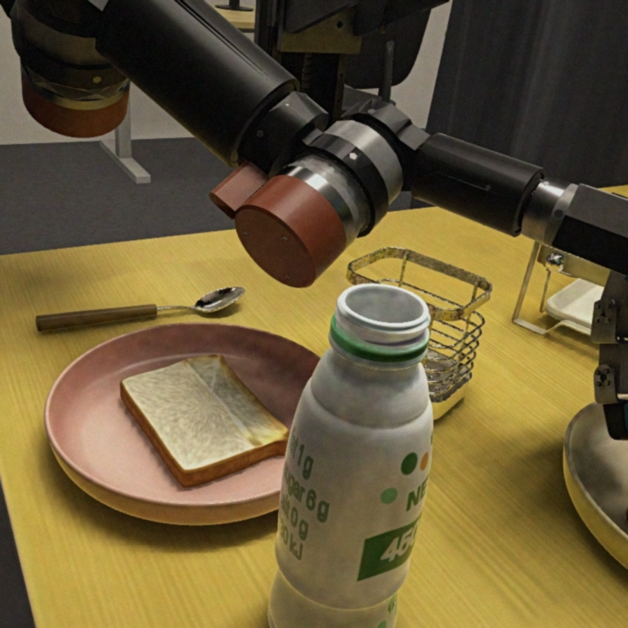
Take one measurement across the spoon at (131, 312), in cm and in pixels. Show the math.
Real span ≈ 18.5 cm
Opposite edges: (35, 326), (241, 296)
Span in pixels = √((241 − 35)² + (326 − 296)²) = 208 px
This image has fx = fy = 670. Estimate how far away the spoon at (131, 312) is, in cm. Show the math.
Distance = focal length × real span / span in pixels = 670 × 18.5 / 208 = 59.6 cm
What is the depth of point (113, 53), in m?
0.462
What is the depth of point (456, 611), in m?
0.376
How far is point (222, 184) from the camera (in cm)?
44.2
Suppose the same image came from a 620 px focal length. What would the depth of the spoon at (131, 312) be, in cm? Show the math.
Distance = focal length × real span / span in pixels = 620 × 18.5 / 208 = 55.1 cm
